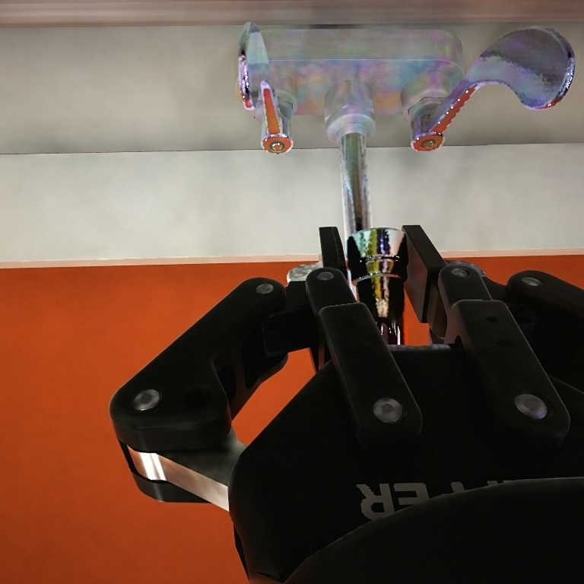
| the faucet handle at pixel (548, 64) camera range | 18.1 centimeters |
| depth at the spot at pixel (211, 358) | 9.6 centimeters |
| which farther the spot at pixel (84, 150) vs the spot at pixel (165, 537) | the spot at pixel (84, 150) |
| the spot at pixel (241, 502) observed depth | 7.1 centimeters |
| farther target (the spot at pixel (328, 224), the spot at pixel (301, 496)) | the spot at pixel (328, 224) |
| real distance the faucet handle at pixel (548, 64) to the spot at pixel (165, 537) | 35.5 centimeters |
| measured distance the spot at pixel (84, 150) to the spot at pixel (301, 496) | 38.9 centimeters |
